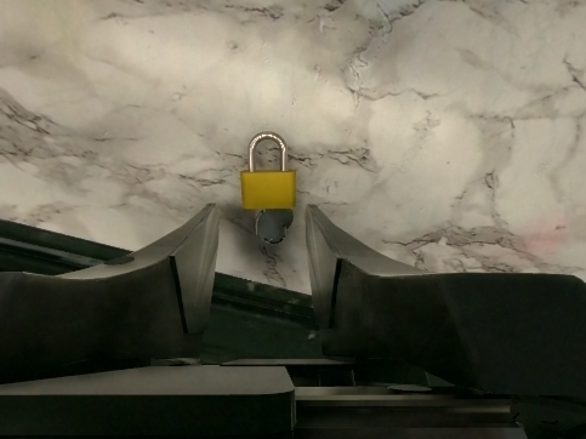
Q1. What is the lateral distance, with direction, from the gripper tips to the point at [319, 101]? Reply in plain English.
A1. The off-center distance of the point at [319, 101] from the gripper centerline is 0.036 m to the right.

Q2. Fingertips to the point at [125, 152]: how far? Reply in plain English.
A2. Distance from the fingertips to the point at [125, 152]: 0.095 m.

Q3. How far off is the point at [494, 142] from the hand's fingertips? Reply in plain English.
A3. Right now, the point at [494, 142] is 0.154 m from the gripper tips.

Q4. find the forward offset of the point at [319, 101] from the fingertips along the gripper's axis
Reply in plain English.
A4. Projected onto the approach axis, the distance from the fingertips to the point at [319, 101] comes to 0.052 m.

